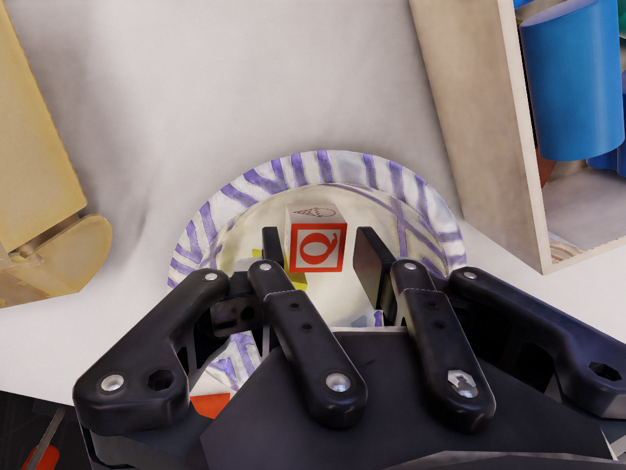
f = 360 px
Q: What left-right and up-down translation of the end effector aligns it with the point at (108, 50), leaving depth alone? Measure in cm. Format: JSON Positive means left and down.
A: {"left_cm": 9, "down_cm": -8}
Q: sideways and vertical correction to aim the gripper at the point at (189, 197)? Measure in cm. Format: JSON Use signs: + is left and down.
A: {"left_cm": 6, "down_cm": -1}
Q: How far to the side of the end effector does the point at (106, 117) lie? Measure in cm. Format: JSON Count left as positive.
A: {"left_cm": 10}
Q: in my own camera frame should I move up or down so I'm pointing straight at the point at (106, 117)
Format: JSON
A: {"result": "up"}
